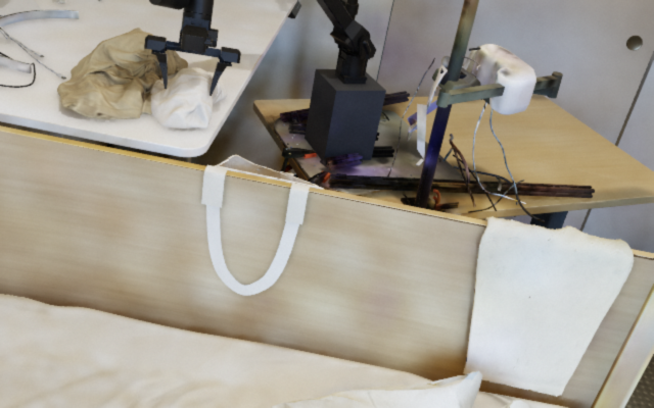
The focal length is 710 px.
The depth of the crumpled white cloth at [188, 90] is 1.44m.
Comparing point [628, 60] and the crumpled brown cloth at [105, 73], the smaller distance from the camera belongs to the crumpled brown cloth at [105, 73].
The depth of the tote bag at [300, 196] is 1.27m.
